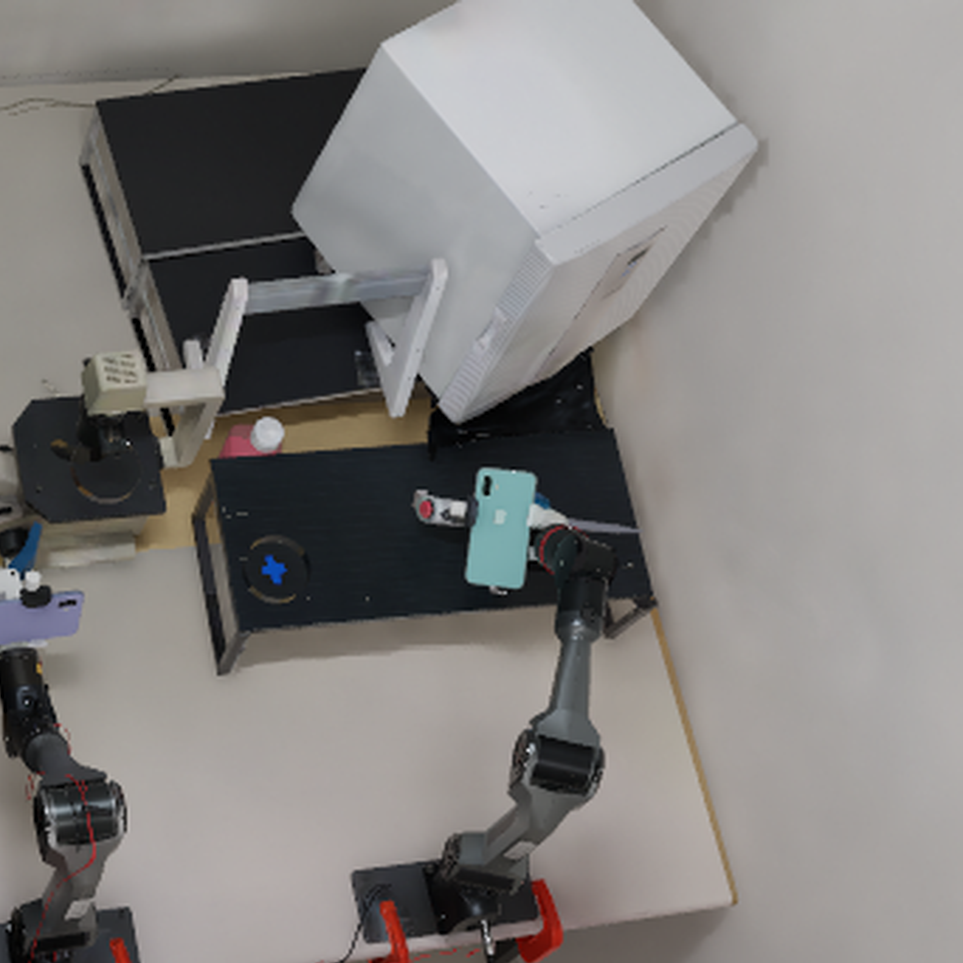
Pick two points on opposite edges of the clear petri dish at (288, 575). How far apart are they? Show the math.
Physical size ≈ 9.3 cm
Opposite edges: (251, 543), (300, 593)
Apparent size = √((300 − 251)² + (593 − 543)²) = 70 px
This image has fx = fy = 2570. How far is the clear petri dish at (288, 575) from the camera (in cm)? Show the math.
Distance = focal length × physical size ÷ apparent size = 2570 × 9.3 ÷ 70 = 341.4 cm
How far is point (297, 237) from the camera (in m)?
3.60
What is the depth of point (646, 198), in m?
3.14
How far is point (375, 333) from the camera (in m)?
3.52
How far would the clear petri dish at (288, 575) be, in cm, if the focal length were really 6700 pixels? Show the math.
Distance = focal length × physical size ÷ apparent size = 6700 × 9.3 ÷ 70 = 890.1 cm
